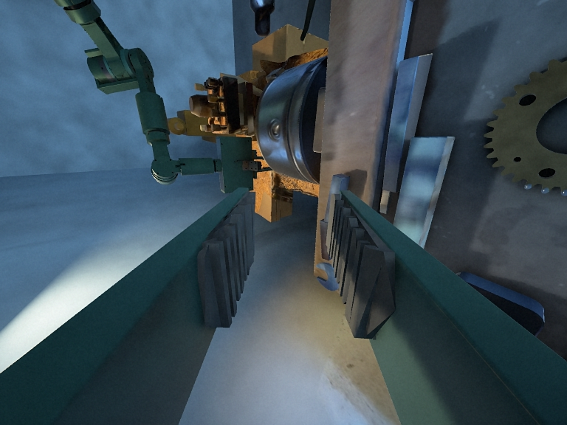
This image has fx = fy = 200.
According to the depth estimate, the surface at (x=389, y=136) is 6.6 in from the camera.
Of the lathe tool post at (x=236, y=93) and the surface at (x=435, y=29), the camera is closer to the surface at (x=435, y=29).
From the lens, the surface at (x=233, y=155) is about 20.7 in away.
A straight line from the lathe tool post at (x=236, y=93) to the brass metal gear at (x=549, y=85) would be 25.8 in long.
